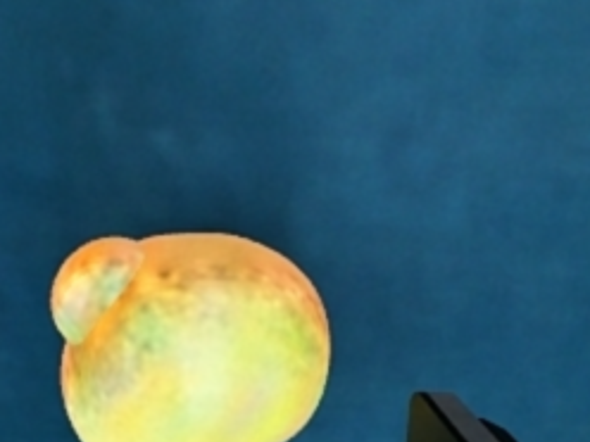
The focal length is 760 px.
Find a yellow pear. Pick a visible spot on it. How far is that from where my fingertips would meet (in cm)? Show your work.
Where the fingertips would meet: pixel (183, 424), depth ≈ 15.1 cm
Yellow pear: pixel (146, 314), depth ≈ 18.4 cm
Forward = object depth − fingertip depth = 18.4 − 15.1 = 3.3 cm
Right of the fingertips ≈ -1.0 cm
Down from the fingertips ≈ -1.9 cm
Total distance = √(forward² + right² + down²) = √(3.3² + (-1.0)² + (-1.9)²) = 3.9 cm
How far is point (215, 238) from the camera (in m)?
0.205
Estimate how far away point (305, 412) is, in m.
0.199
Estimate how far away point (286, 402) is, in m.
0.190
